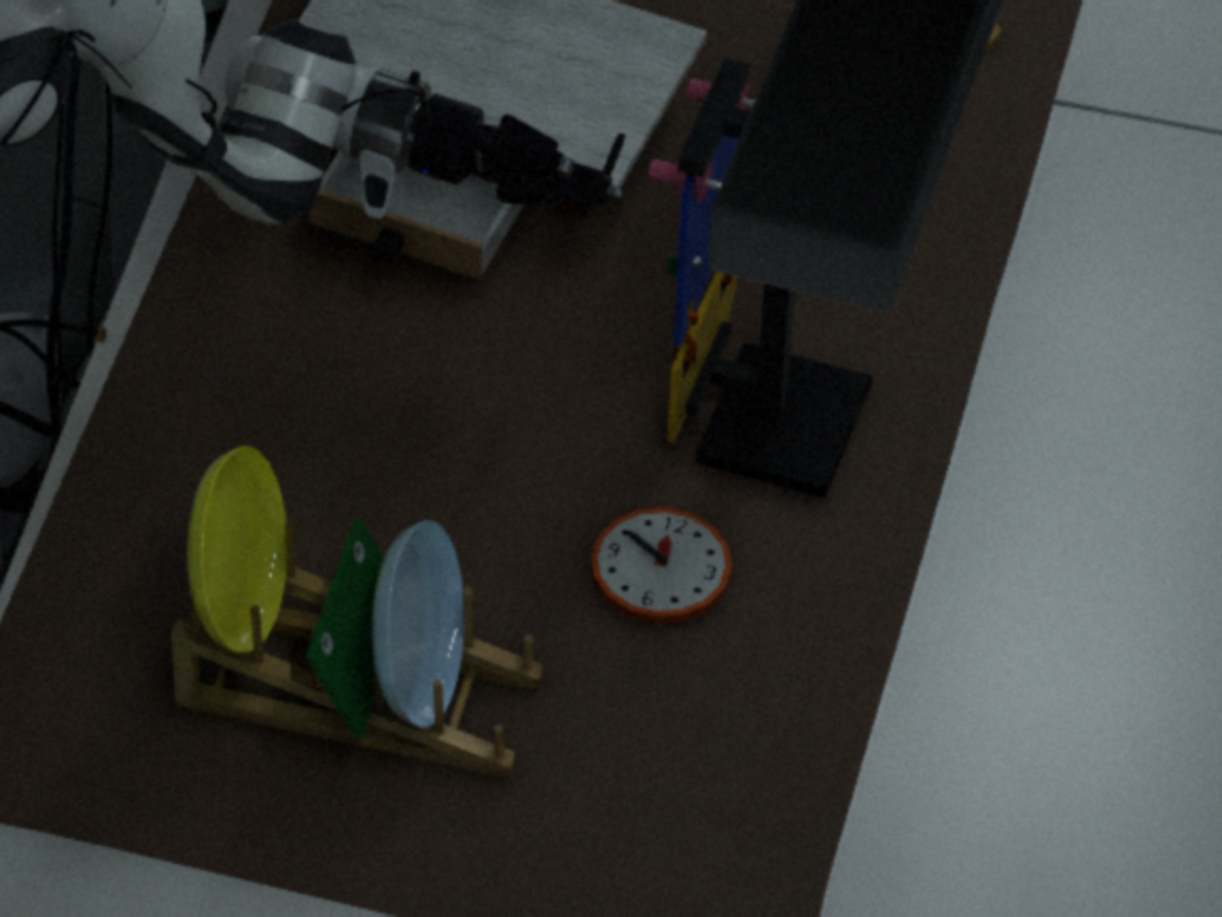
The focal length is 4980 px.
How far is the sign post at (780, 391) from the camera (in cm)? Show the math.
True size ≈ 15.6 cm
Edges: (704, 360), (857, 423)
Size in the image = √((857 - 704)² + (423 - 360)²) = 165 px
Depth = focal length · true size / size in the image = 4980 · 15.6 / 165 = 470.8 cm
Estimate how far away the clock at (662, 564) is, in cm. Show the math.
True size ≈ 12.8 cm
Edges: (592, 572), (729, 558)
Size in the image = √((729 - 592)² + (572 - 558)²) = 138 px
Depth = focal length · true size / size in the image = 4980 · 12.8 / 138 = 461.9 cm
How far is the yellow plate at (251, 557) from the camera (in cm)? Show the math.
True size ≈ 18.1 cm
Edges: (236, 448), (236, 653)
Size in the image = 653 - 448 = 205 px
Depth = focal length · true size / size in the image = 4980 · 18.1 / 205 = 439.7 cm
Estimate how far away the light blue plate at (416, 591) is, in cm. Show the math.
True size ≈ 18.2 cm
Edges: (417, 522), (417, 728)
Size in the image = 728 - 522 = 206 px
Depth = focal length · true size / size in the image = 4980 · 18.2 / 206 = 440.0 cm
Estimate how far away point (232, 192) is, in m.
4.490
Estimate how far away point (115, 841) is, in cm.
439.7
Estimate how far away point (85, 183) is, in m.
5.954
